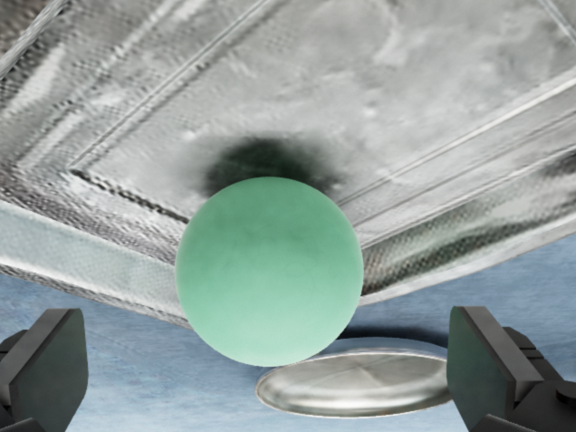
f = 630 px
Tell me the distance from the viewpoint to the green ball at (292, 287). (Unit: centimeters) No need to be exact.
=> 18 centimetres
Tell me the distance from the viewpoint to the point at (144, 219). (Unit: centimeters) No need to be exact.
=> 24 centimetres
Tell me the distance from the viewpoint to the point at (411, 410). (Unit: centimeters) No need to be exact.
=> 44 centimetres
Tell me the distance from the viewpoint to the point at (94, 355). (Unit: centimeters) No need to be exact.
=> 38 centimetres
Tell me the distance from the viewpoint to the point at (95, 55). (Unit: centimeters) No need to be exact.
=> 17 centimetres
